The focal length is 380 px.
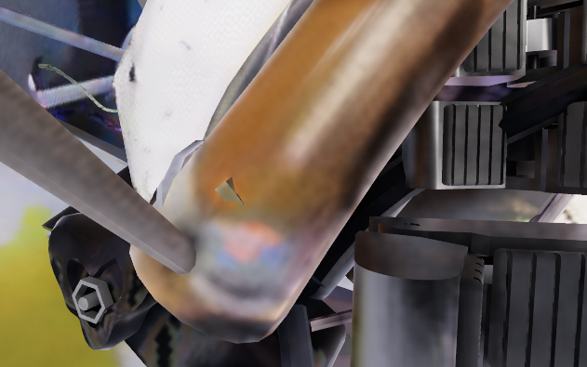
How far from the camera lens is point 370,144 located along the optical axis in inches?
2.75

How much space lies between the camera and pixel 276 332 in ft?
0.356

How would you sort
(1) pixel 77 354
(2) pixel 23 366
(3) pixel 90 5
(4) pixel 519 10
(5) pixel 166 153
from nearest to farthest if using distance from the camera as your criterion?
(4) pixel 519 10 < (5) pixel 166 153 < (2) pixel 23 366 < (1) pixel 77 354 < (3) pixel 90 5

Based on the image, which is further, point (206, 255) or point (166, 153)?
point (166, 153)

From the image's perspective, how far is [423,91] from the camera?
70 mm

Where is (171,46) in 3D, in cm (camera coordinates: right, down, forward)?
(-7.4, -8.3, 22.4)

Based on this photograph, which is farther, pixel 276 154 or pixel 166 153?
pixel 166 153

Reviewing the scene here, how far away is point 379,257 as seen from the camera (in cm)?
5.2

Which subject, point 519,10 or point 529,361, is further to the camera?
point 519,10

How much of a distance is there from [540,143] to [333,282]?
74mm

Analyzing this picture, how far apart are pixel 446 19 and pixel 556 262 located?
4.4 cm

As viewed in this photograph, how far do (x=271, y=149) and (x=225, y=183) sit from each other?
0.035ft

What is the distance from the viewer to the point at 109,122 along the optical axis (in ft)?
4.209

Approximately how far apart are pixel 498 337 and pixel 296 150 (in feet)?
0.149

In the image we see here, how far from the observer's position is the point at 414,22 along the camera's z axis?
6.4cm

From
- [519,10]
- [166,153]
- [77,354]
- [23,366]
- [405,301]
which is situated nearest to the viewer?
[405,301]

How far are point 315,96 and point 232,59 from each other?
0.158m

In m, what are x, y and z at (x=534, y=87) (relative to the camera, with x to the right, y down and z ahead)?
(0.061, -0.024, 0.098)

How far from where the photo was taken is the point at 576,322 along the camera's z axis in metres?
0.065

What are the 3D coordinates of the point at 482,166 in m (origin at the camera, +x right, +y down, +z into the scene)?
(0.048, -0.004, 0.099)

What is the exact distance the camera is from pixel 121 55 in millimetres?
991

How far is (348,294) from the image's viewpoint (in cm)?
48.4

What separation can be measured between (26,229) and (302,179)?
2.465 feet
